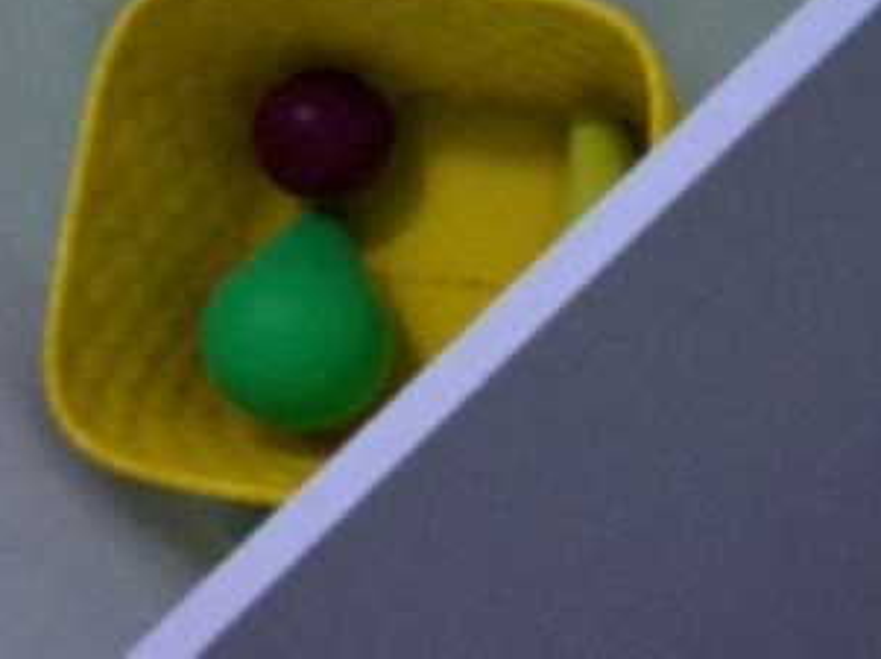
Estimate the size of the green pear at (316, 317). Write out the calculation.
Physical span ≈ 6.6 cm
Endpoints: (211, 377), (374, 285)
Span in pixels = √((374 − 211)² + (377 − 285)²) = 187 px
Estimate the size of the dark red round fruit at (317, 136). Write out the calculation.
Physical span ≈ 5.2 cm
Endpoints: (252, 136), (398, 136)
Span in pixels = 398 − 252 = 146 px
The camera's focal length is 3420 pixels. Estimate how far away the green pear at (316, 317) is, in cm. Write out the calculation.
Distance = focal length × physical span / span in pixels = 3420 × 6.6 / 187 = 120.7 cm
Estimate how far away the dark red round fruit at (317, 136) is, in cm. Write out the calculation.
Distance = focal length × physical span / span in pixels = 3420 × 5.2 / 146 = 121.8 cm
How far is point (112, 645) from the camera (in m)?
1.09
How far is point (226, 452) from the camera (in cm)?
121.0
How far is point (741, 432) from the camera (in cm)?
62.7
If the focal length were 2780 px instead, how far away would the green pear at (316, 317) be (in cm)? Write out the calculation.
Distance = focal length × physical span / span in pixels = 2780 × 6.6 / 187 = 98.1 cm
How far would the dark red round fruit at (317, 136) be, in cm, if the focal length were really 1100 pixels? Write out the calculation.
Distance = focal length × physical span / span in pixels = 1100 × 5.2 / 146 = 39.2 cm
